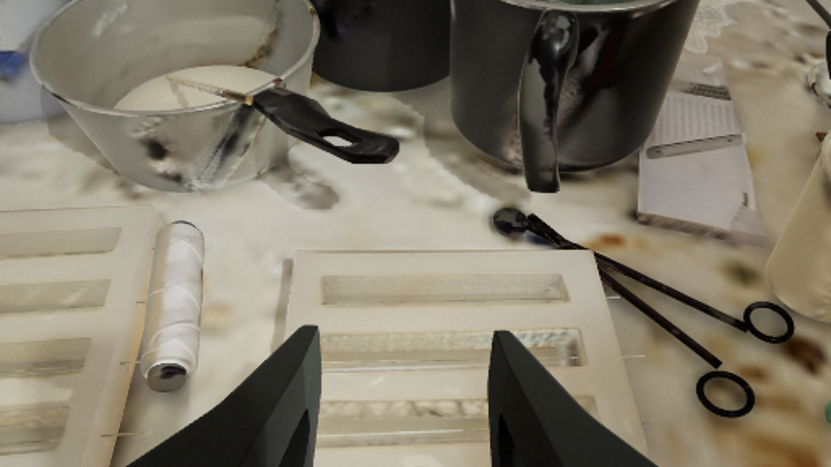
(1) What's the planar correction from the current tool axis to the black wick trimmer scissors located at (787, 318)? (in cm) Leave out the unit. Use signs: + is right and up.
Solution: [21.6, -15.6]
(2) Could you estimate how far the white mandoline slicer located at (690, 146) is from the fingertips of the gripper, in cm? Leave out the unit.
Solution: 42.0
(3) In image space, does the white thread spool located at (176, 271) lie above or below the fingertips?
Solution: above
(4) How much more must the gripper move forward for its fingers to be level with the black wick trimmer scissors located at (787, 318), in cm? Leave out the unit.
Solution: 20.1
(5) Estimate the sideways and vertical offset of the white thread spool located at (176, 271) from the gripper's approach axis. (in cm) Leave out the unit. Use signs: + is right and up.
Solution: [-13.3, -12.5]
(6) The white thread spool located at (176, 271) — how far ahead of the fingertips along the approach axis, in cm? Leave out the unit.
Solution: 20.3
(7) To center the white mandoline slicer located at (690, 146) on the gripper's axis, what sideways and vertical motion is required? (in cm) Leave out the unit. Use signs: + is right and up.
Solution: [20.4, -11.4]
